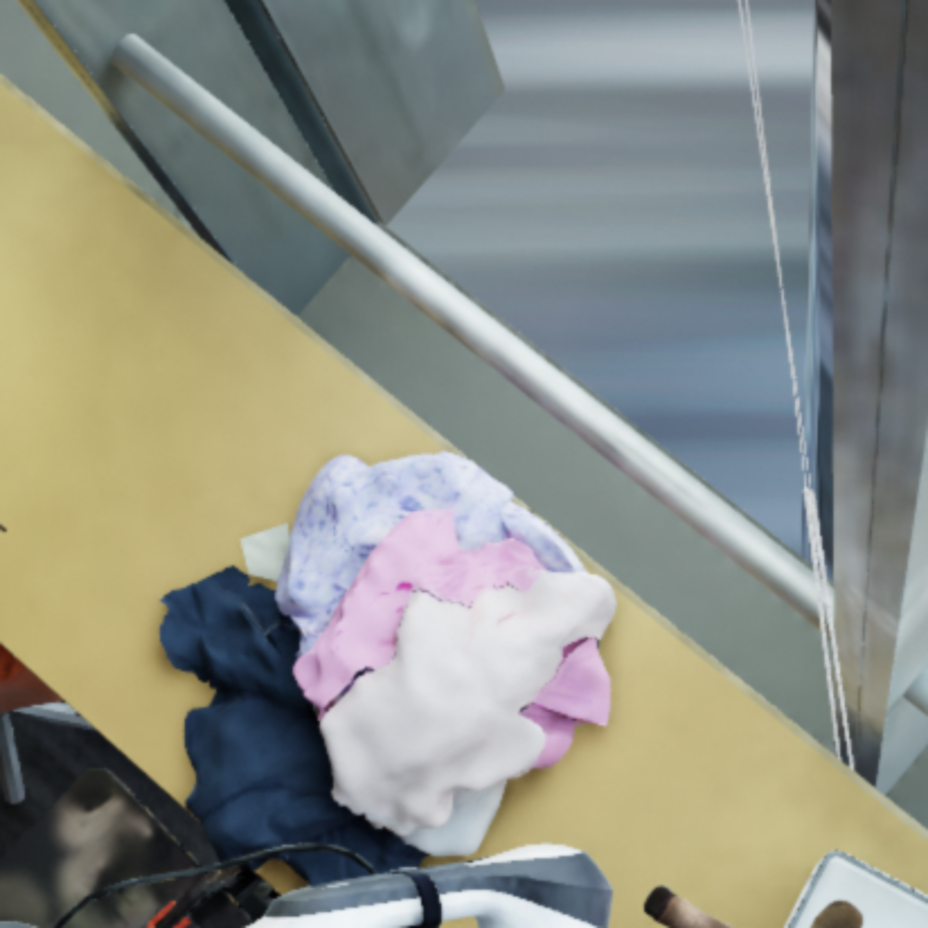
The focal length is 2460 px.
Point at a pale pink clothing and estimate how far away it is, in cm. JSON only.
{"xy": [467, 688], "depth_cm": 234.8}
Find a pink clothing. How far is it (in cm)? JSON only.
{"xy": [433, 541], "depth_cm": 242.8}
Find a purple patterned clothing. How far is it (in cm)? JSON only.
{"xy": [341, 543], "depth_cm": 244.1}
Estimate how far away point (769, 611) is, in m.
3.165
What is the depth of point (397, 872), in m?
1.817
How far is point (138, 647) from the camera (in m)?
2.514
